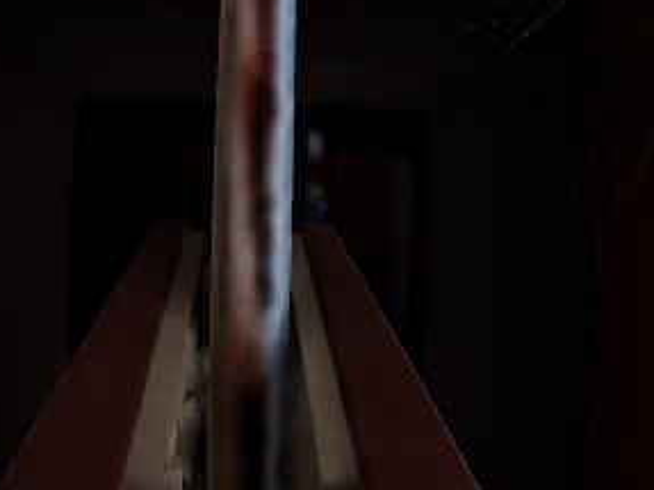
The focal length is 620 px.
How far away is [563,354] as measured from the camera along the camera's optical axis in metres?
0.08

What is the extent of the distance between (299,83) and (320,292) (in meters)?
0.09

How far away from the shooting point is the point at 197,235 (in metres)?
0.06

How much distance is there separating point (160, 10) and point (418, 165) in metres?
0.08

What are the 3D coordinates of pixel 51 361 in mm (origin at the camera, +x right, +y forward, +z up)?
(-61, 127, -26)

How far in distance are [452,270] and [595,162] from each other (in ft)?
0.20

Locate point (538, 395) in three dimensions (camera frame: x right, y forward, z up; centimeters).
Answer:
(3.3, 9.1, -2.3)

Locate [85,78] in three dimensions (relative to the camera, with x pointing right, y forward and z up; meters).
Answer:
(-0.053, 0.127, 0.037)

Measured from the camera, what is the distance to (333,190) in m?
0.15

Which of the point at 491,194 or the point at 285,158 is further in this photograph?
the point at 491,194

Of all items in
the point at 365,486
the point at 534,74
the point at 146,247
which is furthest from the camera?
the point at 534,74

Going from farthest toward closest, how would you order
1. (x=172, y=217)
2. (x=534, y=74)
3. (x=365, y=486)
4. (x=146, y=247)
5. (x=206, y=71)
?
(x=172, y=217), (x=206, y=71), (x=534, y=74), (x=146, y=247), (x=365, y=486)

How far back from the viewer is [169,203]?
0.15 metres

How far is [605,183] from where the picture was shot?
0.07 metres

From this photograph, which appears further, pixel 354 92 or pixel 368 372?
pixel 354 92

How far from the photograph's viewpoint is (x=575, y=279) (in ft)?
0.27

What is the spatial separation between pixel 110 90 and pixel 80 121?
1.4 centimetres

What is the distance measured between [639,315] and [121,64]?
10.5 cm

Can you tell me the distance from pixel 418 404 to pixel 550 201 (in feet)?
0.21

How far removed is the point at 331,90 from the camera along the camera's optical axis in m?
0.14

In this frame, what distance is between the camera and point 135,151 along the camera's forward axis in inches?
5.72

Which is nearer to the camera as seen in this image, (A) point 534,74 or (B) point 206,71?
(A) point 534,74

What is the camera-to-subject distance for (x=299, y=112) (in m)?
0.15
